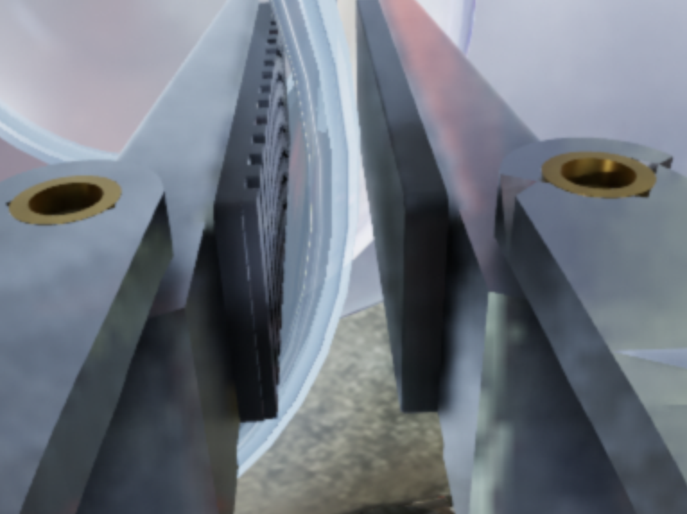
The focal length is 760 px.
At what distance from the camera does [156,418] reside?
43mm

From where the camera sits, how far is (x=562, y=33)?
0.264 meters

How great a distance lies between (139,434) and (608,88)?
26.3cm

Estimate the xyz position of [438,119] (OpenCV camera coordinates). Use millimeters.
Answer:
(8, -11, 63)

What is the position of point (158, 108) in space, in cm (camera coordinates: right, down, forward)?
(-1.6, -1.3, 6.7)

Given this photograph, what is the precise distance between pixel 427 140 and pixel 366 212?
14.7 cm

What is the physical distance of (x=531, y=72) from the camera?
0.892ft

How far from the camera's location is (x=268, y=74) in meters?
0.078

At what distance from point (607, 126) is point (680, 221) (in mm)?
260

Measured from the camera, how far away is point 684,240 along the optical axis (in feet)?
0.118

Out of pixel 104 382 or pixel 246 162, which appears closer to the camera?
pixel 104 382

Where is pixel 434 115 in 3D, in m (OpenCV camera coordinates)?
(0.008, -0.012, 0.064)

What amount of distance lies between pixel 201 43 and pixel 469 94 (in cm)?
3.3

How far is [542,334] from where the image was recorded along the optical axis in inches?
1.62

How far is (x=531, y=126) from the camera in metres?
0.282

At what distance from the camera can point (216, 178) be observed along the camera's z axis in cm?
5.6

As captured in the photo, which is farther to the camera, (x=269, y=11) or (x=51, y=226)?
(x=269, y=11)

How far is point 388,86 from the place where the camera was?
7.3 centimetres

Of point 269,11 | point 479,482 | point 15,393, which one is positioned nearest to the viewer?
point 15,393

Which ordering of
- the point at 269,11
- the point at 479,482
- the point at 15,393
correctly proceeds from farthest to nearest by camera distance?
the point at 269,11
the point at 479,482
the point at 15,393

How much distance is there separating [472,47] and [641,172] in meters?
0.238
